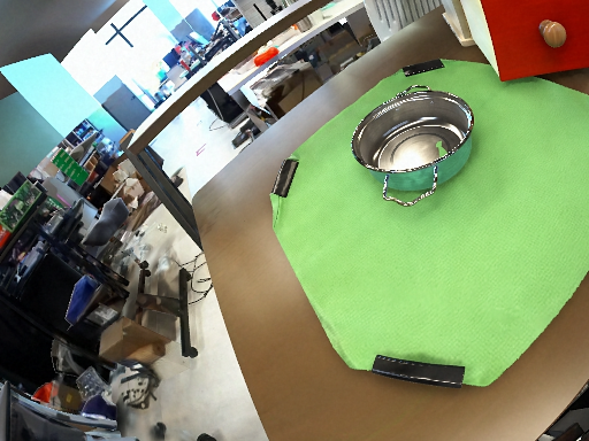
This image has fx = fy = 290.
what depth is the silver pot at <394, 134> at 9.9 inches
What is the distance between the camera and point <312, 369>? 6.5 inches
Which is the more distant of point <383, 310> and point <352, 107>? point <352, 107>
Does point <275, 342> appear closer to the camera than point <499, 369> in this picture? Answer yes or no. no
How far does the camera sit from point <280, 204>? 11.1 inches
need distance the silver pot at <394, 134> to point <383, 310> 6.5 inches
